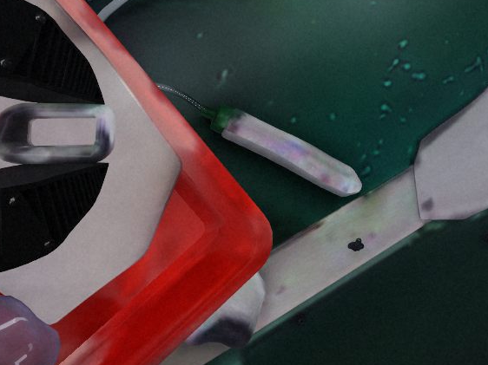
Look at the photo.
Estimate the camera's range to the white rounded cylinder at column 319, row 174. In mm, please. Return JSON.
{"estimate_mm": 335}

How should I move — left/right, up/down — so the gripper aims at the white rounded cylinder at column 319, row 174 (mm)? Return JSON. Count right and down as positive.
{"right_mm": 98, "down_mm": 30}

